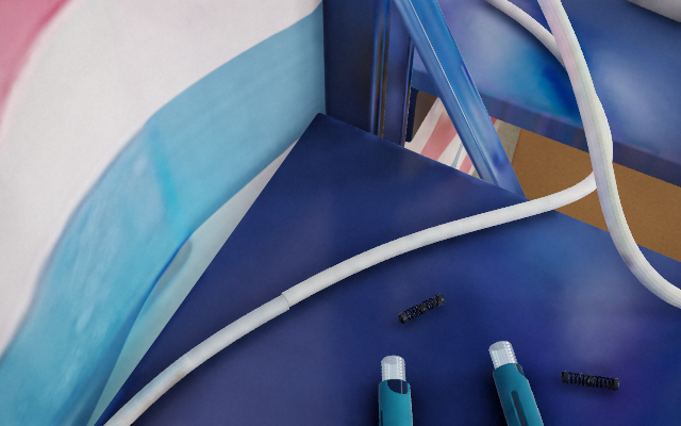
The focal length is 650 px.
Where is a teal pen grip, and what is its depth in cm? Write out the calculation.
Location: (391, 400)
Edge pixels: (378, 390), (410, 390)
Size in the image = 410 − 378 = 32 px
True size ≈ 1.1 cm
Depth = focal length × true size / size in the image = 650 × 1.1 / 32 = 22.3 cm
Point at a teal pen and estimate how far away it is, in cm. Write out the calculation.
Location: (518, 404)
Edge pixels: (498, 391), (527, 381)
Size in the image = √((527 − 498)² + (391 − 381)²) = 31 px
True size ≈ 1.1 cm
Depth = focal length × true size / size in the image = 650 × 1.1 / 31 = 23.1 cm
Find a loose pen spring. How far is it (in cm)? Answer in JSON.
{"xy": [565, 376], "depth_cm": 23.3}
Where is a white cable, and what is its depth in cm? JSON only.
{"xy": [619, 232], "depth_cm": 22.4}
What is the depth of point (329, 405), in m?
0.230
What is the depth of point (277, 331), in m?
0.249
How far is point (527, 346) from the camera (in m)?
0.245
